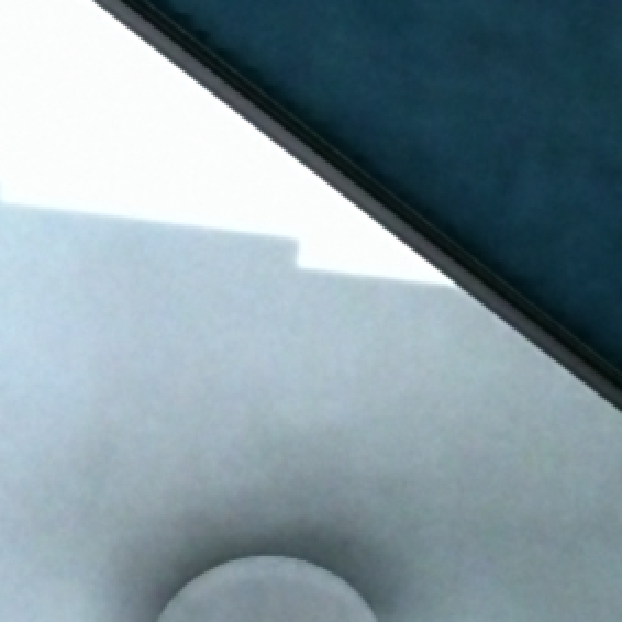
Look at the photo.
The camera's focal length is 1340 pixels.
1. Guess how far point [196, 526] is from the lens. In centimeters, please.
17.2
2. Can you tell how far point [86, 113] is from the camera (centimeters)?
15.4
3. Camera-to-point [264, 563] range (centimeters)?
16.4
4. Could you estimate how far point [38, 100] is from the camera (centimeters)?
15.3
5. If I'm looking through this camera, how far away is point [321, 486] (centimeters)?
17.1
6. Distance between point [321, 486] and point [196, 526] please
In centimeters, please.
1.7
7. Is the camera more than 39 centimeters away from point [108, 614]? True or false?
False.
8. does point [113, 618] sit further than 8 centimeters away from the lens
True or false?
True.
